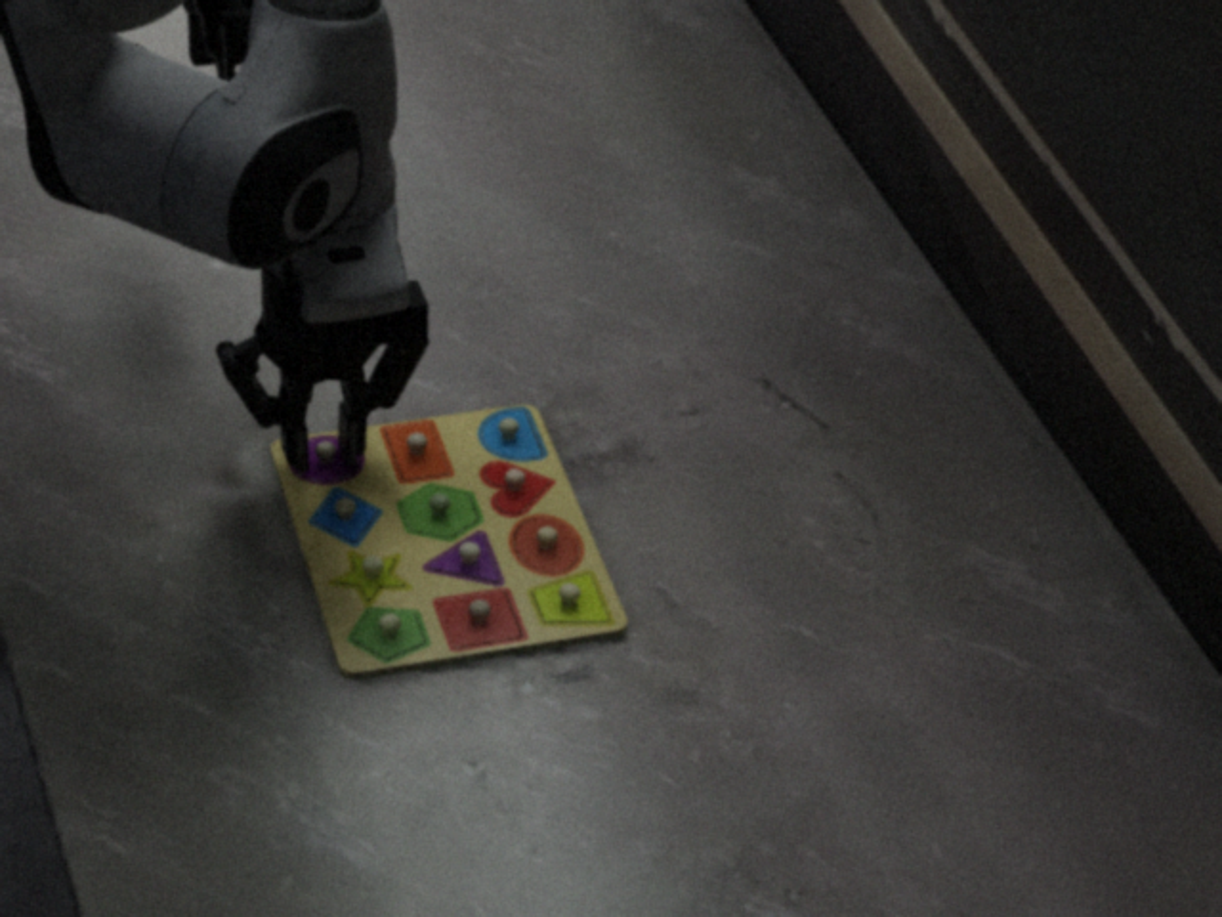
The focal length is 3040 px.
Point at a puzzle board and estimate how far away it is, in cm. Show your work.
Pixel: (457, 449)
Opposite edges: (303, 562), (584, 517)
Size in the image = sqrt((584 - 303)**2 + (562 - 517)**2) = 285 px
True size ~ 18.1 cm
Distance from the camera = focal length * true size / size in the image = 3040 * 18.1 / 285 = 193.1 cm
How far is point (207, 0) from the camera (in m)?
1.96
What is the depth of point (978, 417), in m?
2.04
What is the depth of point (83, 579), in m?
1.87
